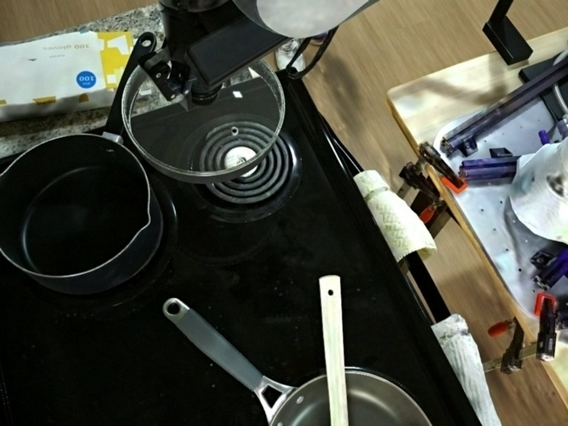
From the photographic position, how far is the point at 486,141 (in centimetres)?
101.9

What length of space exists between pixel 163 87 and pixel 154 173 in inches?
10.99

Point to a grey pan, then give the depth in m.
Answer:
(295, 412), 0.670 m

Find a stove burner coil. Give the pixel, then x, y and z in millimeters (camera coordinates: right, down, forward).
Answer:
(248, 177), at (-54, -53, 819)

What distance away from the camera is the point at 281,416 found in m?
0.652

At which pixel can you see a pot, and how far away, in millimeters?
(71,245), 761 millimeters

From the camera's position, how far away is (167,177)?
0.831 meters

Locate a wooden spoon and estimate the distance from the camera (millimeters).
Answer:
(334, 351), 661 millimeters

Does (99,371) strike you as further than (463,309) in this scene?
No

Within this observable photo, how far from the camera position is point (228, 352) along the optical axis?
647 millimetres

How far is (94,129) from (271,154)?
0.284 metres

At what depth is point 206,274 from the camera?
76.9cm

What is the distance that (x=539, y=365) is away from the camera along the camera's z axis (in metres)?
1.631

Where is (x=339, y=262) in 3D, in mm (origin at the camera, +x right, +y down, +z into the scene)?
(81, 72, 783)

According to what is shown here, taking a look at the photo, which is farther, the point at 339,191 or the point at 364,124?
the point at 364,124

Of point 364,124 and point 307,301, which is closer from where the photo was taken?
point 307,301

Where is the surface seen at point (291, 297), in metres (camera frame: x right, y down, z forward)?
(0.011, 0.119, 0.759)

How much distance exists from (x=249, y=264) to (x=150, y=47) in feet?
1.147

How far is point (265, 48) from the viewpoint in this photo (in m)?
0.480

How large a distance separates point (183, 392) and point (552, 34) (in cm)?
102.5

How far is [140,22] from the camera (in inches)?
40.36
